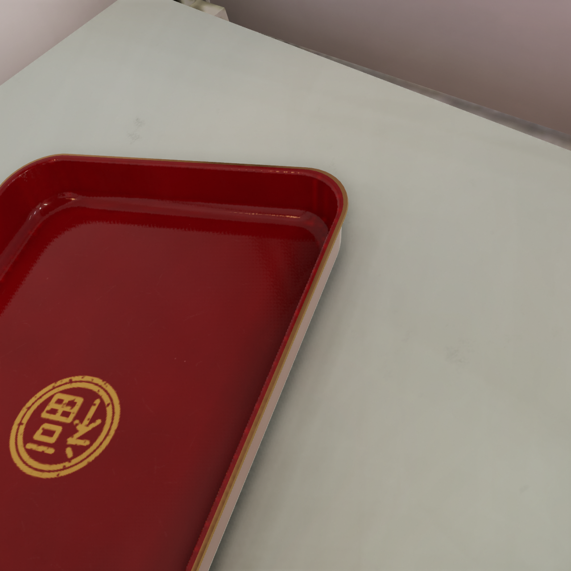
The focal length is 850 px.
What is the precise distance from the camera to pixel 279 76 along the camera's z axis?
1.406ft

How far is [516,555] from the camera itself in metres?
0.244

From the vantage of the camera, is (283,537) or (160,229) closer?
(283,537)

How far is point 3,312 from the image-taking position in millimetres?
360

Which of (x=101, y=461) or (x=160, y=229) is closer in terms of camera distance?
(x=101, y=461)

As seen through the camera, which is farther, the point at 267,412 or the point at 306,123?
the point at 306,123

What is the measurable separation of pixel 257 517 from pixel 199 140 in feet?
0.664

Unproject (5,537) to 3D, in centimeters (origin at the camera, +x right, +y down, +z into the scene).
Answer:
(-9.4, 8.5, 28.6)

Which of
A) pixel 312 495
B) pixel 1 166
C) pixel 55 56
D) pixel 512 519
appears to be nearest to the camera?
pixel 512 519

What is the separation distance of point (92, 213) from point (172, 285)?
6.9 centimetres

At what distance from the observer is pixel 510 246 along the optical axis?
31.9 cm

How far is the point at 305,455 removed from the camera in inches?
11.12

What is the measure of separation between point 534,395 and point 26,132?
30.5 cm

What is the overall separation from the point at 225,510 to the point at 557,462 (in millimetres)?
102

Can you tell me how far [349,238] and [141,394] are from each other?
0.103 meters

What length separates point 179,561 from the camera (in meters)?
0.265

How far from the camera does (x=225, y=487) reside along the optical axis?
0.832ft

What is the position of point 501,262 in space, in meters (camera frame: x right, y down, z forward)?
(0.080, -0.009, 0.315)

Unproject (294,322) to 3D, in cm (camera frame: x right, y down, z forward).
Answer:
(0.3, 1.3, 28.9)

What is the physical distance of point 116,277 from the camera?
0.357 meters

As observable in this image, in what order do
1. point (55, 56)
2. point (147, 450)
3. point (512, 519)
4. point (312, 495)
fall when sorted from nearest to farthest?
point (512, 519) → point (312, 495) → point (147, 450) → point (55, 56)

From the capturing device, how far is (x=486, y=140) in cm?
36.0

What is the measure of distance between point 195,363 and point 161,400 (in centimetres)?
1.9
